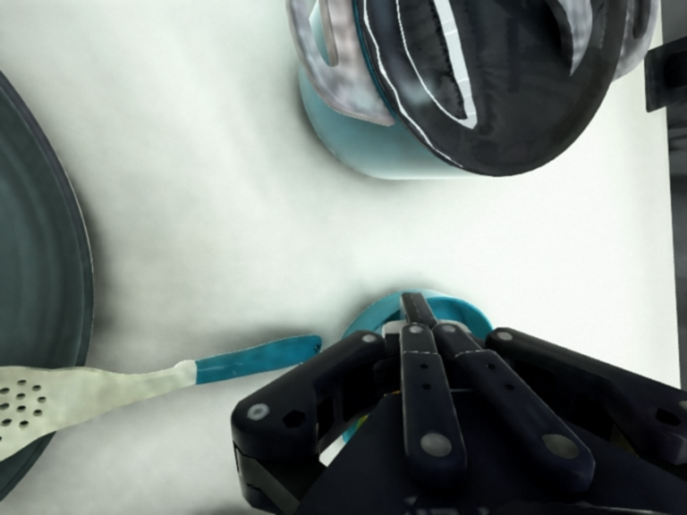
* **the slotted utensil at (73, 393) camera distance:** 12.5 centimeters
* **which nearer the teal pot at (352, 112) vs pixel (165, 28):** The teal pot at (352, 112)
* **camera depth of pixel (34, 356):** 14.3 centimeters
* **closer one (pixel (296, 433), pixel (317, 22)):** Pixel (296, 433)
* **closer: pixel (665, 274) or pixel (332, 375):** Pixel (332, 375)
* **lens-to-pixel (190, 239) distance:** 16.5 centimeters
